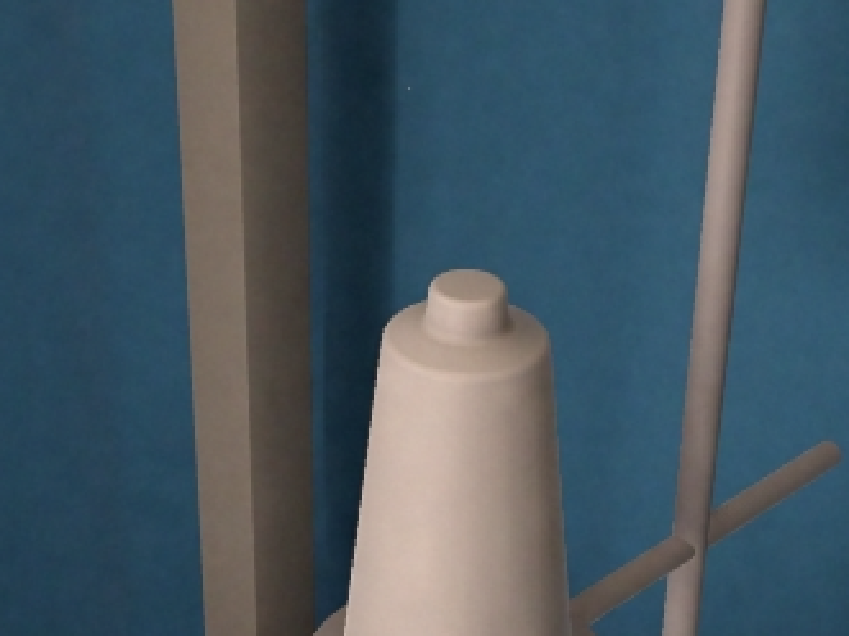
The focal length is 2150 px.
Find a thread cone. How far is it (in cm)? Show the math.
Pixel: (462, 552)
Endpoints: (361, 502), (561, 502)
Span in the image = 561 - 361 = 200 px
Real span ≈ 5.4 cm
Distance = focal length * real span / span in the image = 2150 * 5.4 / 200 = 58.0 cm
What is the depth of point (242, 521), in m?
1.077
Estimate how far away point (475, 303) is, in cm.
55.0
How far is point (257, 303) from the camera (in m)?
1.008
